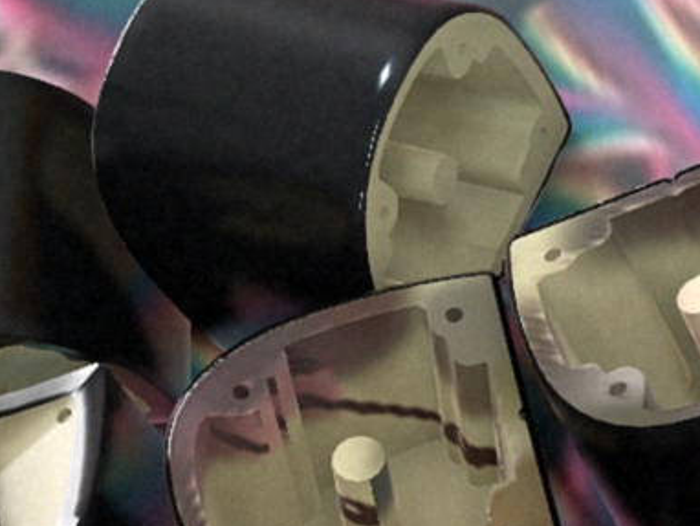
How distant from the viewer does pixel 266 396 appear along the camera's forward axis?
0.611 metres

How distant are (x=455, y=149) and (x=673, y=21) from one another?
1.46 inches

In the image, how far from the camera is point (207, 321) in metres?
0.654

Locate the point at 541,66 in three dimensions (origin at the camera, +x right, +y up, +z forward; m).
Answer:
(0.026, 0.027, 0.655)

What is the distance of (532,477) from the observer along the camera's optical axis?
59.9 cm

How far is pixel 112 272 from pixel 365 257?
0.139ft

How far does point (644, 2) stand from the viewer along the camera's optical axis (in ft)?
2.206

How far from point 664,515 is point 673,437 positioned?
16mm

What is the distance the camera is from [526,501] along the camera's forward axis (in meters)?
0.597

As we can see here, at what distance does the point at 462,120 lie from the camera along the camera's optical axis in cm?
66.0

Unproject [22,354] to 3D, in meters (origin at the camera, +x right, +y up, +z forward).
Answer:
(-0.044, -0.012, 0.639)

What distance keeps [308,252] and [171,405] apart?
0.138 feet

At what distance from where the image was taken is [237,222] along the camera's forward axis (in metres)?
0.630

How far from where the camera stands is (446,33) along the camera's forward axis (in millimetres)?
629

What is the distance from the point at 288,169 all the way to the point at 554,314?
4.0 cm

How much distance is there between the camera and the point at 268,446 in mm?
617

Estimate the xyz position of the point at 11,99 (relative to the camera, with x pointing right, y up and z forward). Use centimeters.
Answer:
(-4.6, 2.2, 64.8)
